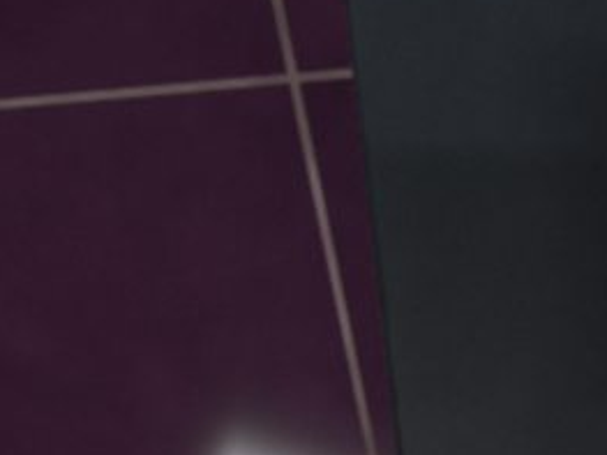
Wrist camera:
Query: Distance of the spot at (199, 135) from the lens? Round it. Reply in plain English.
Result: 54 centimeters, roughly.
Query: Can you see whether the spot at (183, 139) or the spot at (381, 123) is farther from the camera? Reply in plain English.
Result: The more distant is the spot at (183, 139).
Query: Give the depth of the spot at (81, 433) relative to the camera. Round it. Reply in plain English.
Result: The camera is 64 centimeters from the spot at (81, 433).
Query: Would you say the spot at (331, 38) is behind the spot at (105, 439), depth-wise, from the camera's view? Return a boolean.
Result: false
Query: How far into the scene is the spot at (317, 192), counting from the camera? Round it. Reply in plain English.
Result: Somewhere near 55 centimeters.
Query: Could you tell me how far apart the spot at (183, 139) and the spot at (317, 192) really are? Round it. Reply in plain English.
Result: About 6 centimeters, straight-line.
